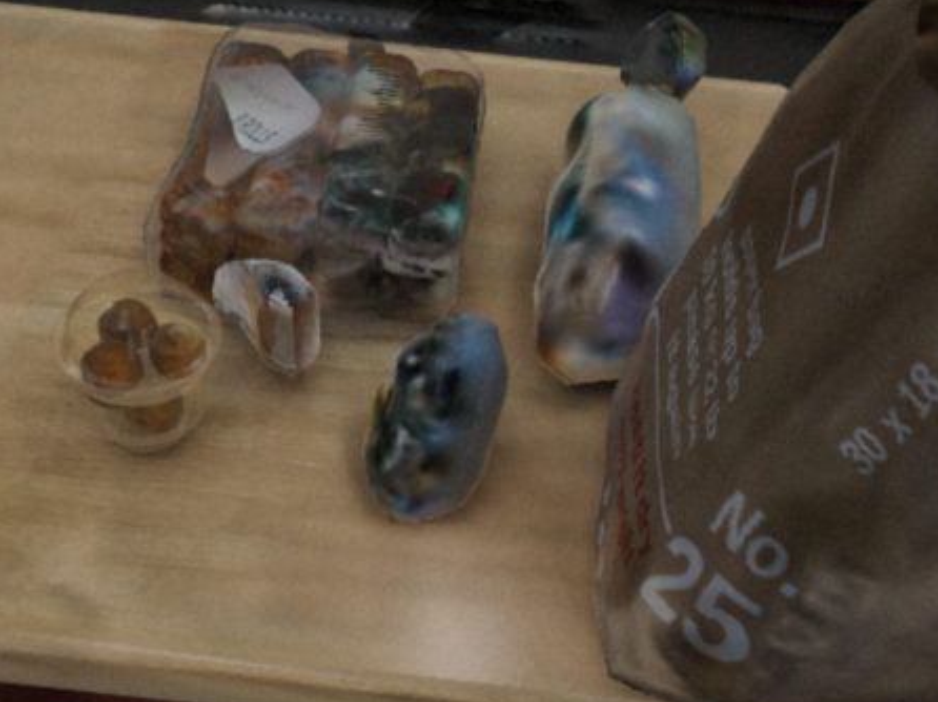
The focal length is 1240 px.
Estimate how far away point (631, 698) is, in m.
0.60
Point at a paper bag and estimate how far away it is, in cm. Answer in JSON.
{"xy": [911, 497], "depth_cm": 42.5}
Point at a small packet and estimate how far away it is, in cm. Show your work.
Pixel: (465, 364)
Edge pixels: (403, 520), (466, 311)
Span in the image = sqrt((466 - 403)^2 + (520 - 311)^2) = 218 px
True span: about 11.9 cm
Distance = focal length * true span / span in the image = 1240 * 11.9 / 218 = 67.7 cm
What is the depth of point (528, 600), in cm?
63.3
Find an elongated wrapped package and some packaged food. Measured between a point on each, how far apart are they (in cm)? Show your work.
Elongated wrapped package: at (621, 251), depth: about 70.6 cm
Packaged food: at (284, 143), depth: about 74.4 cm
Gap in the image plane: about 20.7 cm
Depth gap = 74.4 - 70.6 = 3.8 cm
Distance = sqrt(gap in the image plane^2 + depth gap^2) = sqrt(20.7^2 + 3.8^2) = 21.0 cm
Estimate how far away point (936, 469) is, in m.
0.41
